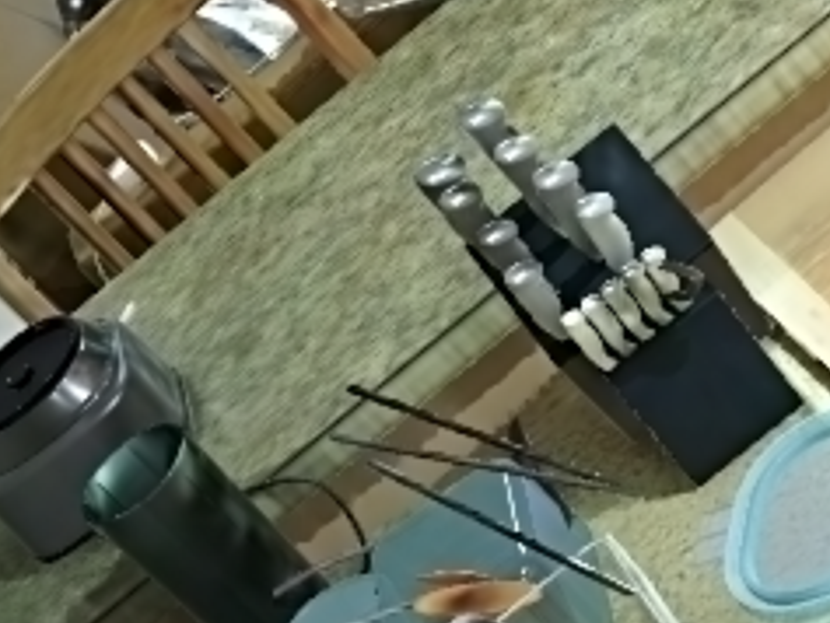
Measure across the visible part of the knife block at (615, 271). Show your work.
Actual span ≈ 12.9 cm
Endpoints: (532, 338), (689, 212)
Span in the image = √((689 − 532)² + (338 − 212)²) = 201 px
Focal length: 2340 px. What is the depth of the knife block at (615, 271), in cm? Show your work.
Depth = focal length × actual span ÷ span in the image = 2340 × 12.9 ÷ 201 = 150.2 cm
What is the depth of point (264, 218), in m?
2.024
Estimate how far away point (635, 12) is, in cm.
187.2
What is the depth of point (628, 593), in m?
1.370
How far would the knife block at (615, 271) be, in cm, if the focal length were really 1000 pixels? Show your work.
Depth = focal length × actual span ÷ span in the image = 1000 × 12.9 ÷ 201 = 64.2 cm
